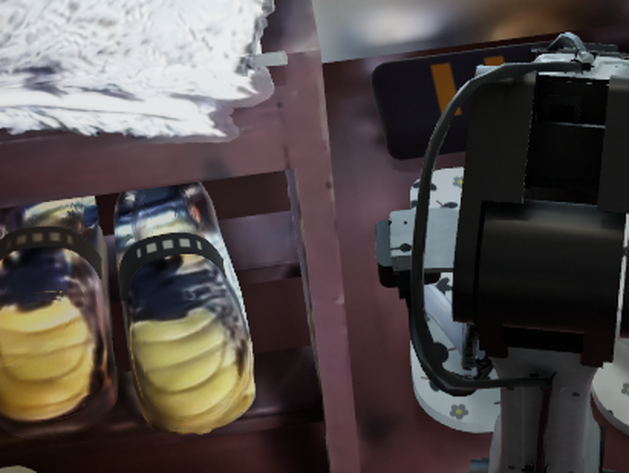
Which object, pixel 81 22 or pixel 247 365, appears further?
pixel 247 365

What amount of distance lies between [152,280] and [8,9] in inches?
11.93

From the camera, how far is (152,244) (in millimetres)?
1117

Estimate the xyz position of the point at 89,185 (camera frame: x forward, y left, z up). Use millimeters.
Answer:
(907, 114, 26)

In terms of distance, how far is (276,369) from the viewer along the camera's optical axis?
3.786 ft

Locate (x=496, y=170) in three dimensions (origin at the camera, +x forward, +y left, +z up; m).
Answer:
(0.827, -0.086, 0.031)

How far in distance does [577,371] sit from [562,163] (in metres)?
0.105

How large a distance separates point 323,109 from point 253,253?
1.148 ft

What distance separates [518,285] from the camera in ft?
2.678

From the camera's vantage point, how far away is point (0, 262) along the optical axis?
1137 millimetres

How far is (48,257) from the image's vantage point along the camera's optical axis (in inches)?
44.47

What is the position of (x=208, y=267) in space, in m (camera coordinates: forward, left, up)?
(1.123, 0.067, -0.020)

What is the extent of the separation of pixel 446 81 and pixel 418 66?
0.092ft

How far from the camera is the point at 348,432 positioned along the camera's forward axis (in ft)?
3.576

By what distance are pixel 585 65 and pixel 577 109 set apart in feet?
0.120

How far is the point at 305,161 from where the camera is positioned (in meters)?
0.911

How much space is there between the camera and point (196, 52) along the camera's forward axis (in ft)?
2.756

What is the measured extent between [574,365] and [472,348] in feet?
1.168

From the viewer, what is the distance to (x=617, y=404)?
4.045ft
